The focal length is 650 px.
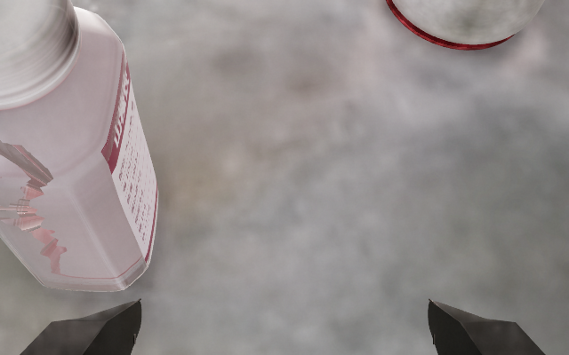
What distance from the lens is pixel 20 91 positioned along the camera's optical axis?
16.4cm

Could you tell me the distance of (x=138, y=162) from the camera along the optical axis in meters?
0.244

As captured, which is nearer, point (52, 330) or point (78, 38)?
point (52, 330)

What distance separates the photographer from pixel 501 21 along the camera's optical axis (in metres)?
0.344

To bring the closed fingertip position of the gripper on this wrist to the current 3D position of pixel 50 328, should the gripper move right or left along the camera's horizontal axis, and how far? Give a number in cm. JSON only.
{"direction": "left", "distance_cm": 4.9}

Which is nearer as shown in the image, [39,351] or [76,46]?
[39,351]

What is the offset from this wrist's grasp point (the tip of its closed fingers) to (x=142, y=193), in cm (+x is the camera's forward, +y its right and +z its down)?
(7.7, -5.6, -2.8)

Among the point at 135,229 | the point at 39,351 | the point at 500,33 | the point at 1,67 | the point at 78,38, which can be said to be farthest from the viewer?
the point at 500,33

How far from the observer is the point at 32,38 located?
157 millimetres

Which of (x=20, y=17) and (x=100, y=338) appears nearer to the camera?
(x=100, y=338)

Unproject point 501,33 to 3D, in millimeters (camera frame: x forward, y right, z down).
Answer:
(354, 119, -79)

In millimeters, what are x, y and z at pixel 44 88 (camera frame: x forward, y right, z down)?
(169, -63, -23)

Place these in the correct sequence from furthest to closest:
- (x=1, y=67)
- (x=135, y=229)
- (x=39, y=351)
(x=135, y=229) → (x=1, y=67) → (x=39, y=351)

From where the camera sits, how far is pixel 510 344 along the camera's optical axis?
12.9cm

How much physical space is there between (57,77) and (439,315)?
116mm

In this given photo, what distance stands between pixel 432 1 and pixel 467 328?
0.796 ft

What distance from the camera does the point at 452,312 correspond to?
0.154m

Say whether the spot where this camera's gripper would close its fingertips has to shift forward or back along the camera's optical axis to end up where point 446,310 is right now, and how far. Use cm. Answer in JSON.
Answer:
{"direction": "back", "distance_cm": 2.3}

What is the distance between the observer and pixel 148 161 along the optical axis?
0.269 m

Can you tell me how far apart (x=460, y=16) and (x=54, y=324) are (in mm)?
273

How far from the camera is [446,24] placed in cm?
34.9

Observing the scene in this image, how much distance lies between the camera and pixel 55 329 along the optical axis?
137mm

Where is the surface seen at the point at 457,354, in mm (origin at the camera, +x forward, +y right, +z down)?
(143, 38, 39)

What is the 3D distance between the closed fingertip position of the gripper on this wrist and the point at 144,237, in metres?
0.108

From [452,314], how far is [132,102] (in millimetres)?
133

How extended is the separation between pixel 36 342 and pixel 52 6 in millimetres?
83
